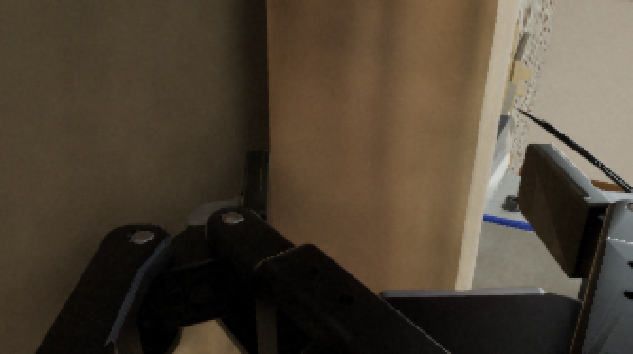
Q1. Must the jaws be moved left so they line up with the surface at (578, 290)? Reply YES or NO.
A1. NO

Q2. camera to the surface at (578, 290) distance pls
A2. That's 47.1 cm.

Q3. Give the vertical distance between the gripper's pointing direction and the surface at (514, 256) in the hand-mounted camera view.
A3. I'd say 21.1 cm down.

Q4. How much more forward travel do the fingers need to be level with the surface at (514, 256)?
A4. Something like 25.3 cm.

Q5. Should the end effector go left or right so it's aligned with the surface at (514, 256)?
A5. Should be right.

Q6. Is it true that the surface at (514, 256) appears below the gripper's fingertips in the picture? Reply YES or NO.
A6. YES.

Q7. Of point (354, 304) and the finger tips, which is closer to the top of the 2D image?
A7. The finger tips are closer to the top edge than point (354, 304).

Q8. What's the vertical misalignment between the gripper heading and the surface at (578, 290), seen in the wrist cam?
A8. Jog 22.4 cm down.

